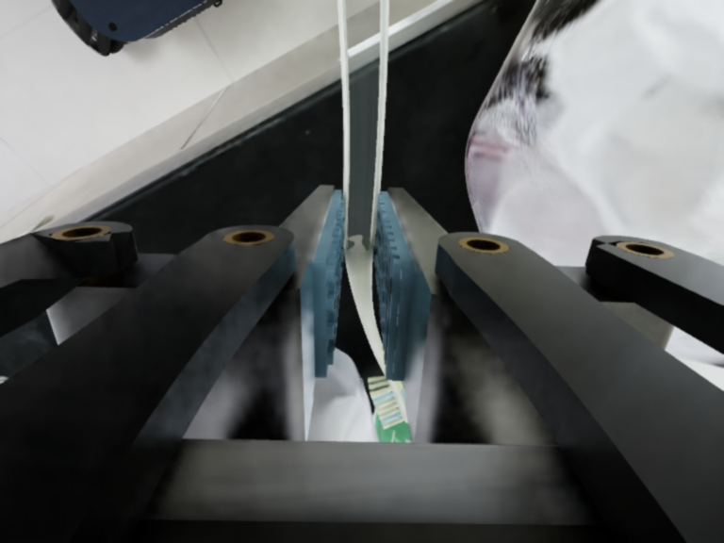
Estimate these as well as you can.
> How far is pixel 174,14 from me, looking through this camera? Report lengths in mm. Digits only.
648
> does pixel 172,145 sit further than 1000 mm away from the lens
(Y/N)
N.
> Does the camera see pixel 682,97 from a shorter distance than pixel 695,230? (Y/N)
Y.
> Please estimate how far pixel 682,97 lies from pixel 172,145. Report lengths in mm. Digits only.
486
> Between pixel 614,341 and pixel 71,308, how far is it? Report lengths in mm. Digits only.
54
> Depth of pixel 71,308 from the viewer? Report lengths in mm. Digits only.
43
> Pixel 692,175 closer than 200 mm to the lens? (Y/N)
Y.
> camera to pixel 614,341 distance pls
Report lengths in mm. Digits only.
27
